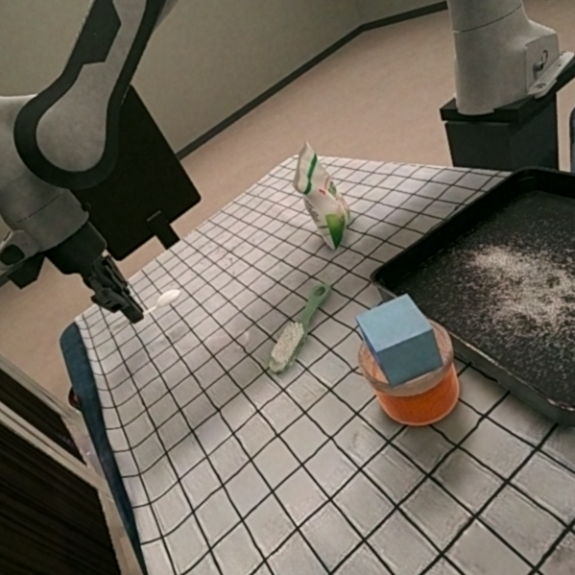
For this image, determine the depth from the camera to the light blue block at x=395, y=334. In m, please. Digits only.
0.343
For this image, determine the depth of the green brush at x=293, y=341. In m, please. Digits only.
0.539
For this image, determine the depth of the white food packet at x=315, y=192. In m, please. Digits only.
0.625
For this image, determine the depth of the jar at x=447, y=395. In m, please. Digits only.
0.384
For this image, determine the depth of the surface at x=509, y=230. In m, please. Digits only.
0.545
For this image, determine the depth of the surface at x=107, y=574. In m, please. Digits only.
0.908
